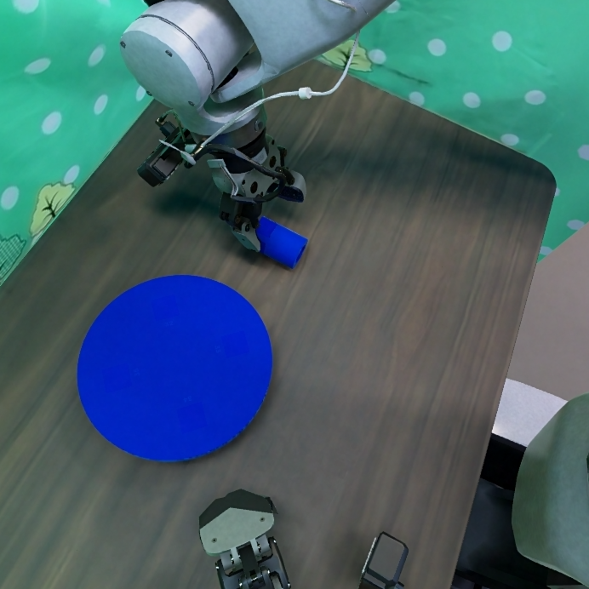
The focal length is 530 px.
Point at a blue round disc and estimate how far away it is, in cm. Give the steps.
Pixel: (203, 358)
Edges: (77, 368), (271, 368)
Size in pixels = 271 − 77 = 194 px
Physical size ≈ 20.0 cm
Depth = focal length × physical size / size in pixels = 530 × 20.0 / 194 = 54.6 cm
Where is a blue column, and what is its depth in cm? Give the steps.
Pixel: (286, 247)
Edges: (270, 257), (285, 227)
Size in pixels = √((285 − 270)² + (257 − 227)²) = 34 px
Physical size ≈ 4.3 cm
Depth = focal length × physical size / size in pixels = 530 × 4.3 / 34 = 67.0 cm
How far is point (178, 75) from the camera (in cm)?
40.5
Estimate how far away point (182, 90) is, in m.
0.418
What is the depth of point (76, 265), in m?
0.642
